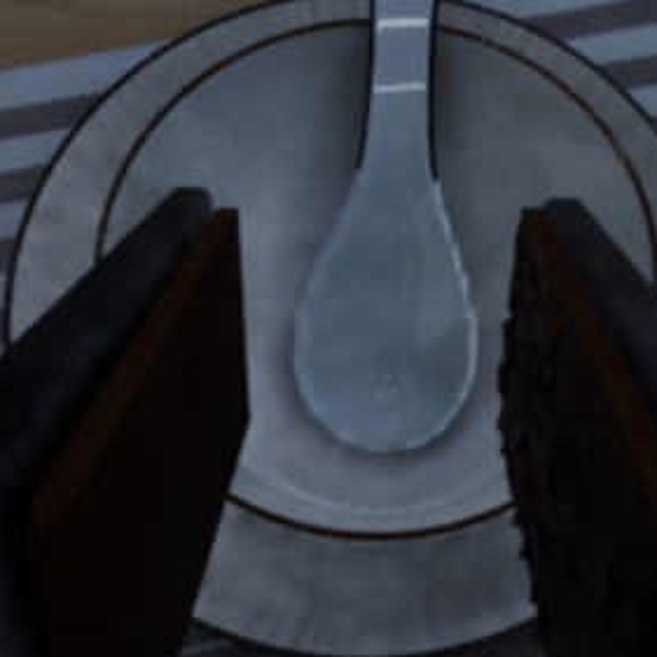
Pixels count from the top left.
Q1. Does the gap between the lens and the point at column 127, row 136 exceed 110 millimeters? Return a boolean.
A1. true

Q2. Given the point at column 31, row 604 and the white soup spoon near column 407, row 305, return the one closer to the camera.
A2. the point at column 31, row 604

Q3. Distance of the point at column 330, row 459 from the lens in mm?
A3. roughly 205 millimeters

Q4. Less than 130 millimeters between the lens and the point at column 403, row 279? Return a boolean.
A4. false

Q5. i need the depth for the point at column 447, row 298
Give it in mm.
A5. roughly 204 millimeters

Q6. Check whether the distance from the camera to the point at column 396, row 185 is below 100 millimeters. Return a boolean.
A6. false

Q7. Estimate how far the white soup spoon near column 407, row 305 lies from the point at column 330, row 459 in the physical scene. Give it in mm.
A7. roughly 43 millimeters

